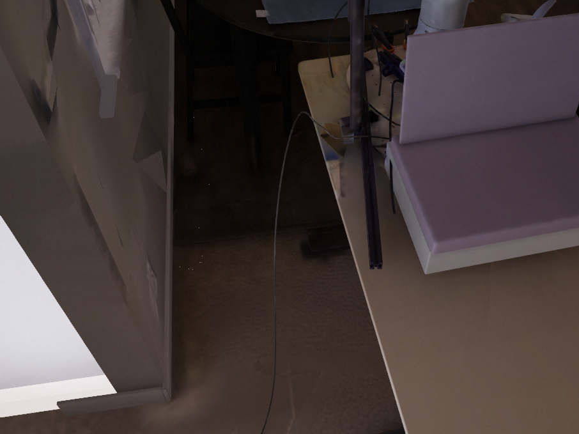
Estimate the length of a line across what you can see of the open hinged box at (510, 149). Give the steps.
Real span ≈ 40.4 cm
Opposite edges: (489, 24), (525, 237)
Span in pixels = √((525 - 489)² + (237 - 24)²) = 216 px
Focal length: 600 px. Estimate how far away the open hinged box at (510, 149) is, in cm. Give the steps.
Depth = focal length · real span / span in pixels = 600 · 40.4 / 216 = 112.2 cm
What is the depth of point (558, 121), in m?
1.31
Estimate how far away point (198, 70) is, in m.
2.83
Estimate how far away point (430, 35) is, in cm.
110.3
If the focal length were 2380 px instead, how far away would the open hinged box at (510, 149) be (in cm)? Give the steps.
Depth = focal length · real span / span in pixels = 2380 · 40.4 / 216 = 445.1 cm
